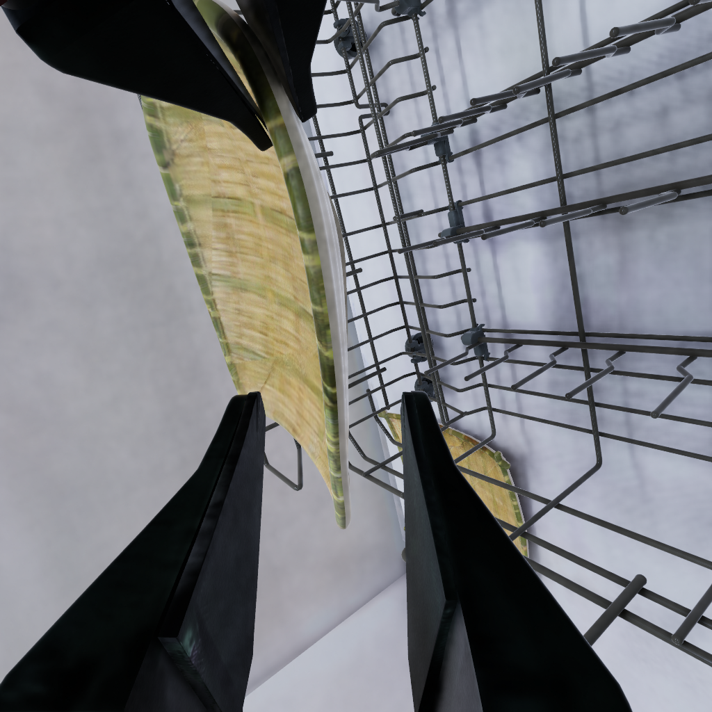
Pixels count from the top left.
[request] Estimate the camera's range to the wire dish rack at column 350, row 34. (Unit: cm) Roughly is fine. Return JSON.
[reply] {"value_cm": 45}
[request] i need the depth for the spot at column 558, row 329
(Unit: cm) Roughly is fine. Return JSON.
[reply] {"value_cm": 41}
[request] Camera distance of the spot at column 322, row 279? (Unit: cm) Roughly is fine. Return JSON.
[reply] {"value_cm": 13}
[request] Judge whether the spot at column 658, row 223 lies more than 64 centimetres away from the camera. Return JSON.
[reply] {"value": false}
